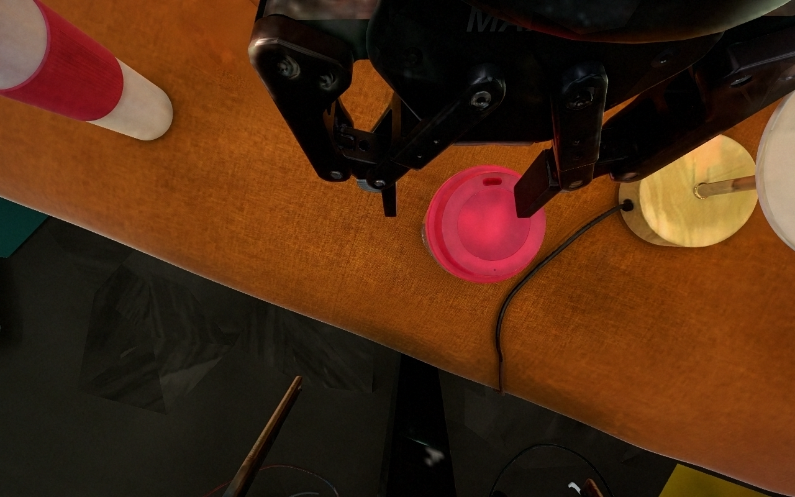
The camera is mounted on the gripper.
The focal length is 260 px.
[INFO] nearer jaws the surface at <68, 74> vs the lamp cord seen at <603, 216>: The lamp cord seen at <603, 216>
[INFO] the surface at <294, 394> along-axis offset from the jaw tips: 10.3 cm
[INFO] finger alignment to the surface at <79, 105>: 33.0 cm to the left, then 12.2 cm up
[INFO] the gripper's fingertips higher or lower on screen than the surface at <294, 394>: Higher
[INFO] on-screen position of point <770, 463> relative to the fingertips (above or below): Below
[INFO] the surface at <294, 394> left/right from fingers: 12.9 cm to the left
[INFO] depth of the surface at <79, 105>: 24.0 cm
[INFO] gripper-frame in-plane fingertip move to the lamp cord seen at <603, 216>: 19.0 cm to the right, then 4.4 cm up
